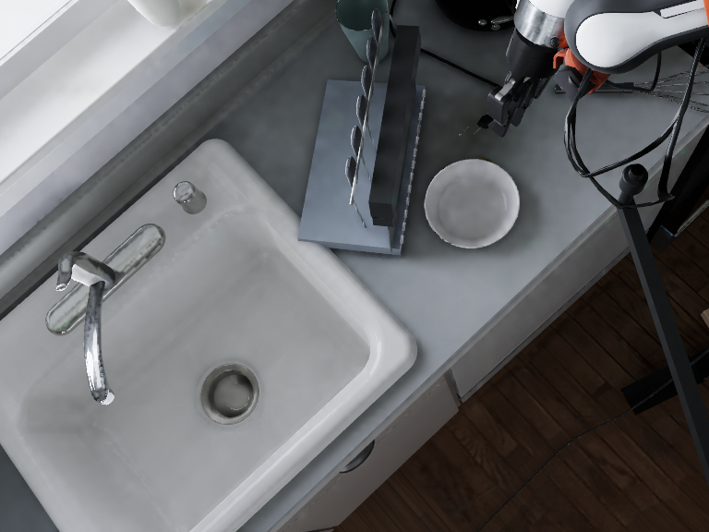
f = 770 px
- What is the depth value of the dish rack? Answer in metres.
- Approximately 1.3 m.
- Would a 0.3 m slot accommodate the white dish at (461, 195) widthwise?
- Yes.
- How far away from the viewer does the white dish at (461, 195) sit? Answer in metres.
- Approximately 1.3 m.
